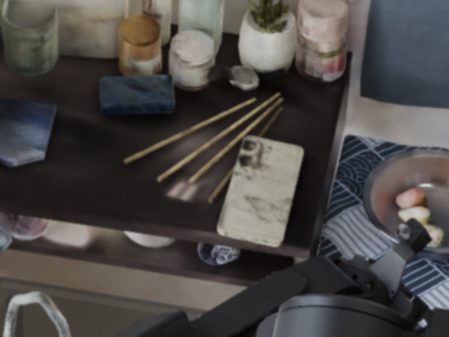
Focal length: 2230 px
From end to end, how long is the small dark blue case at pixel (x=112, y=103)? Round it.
around 0.1 metres

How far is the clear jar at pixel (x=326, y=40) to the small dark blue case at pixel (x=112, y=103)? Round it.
Roughly 0.3 metres in a straight line.

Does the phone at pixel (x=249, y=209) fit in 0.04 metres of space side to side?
No

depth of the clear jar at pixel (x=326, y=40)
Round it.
About 2.8 metres.

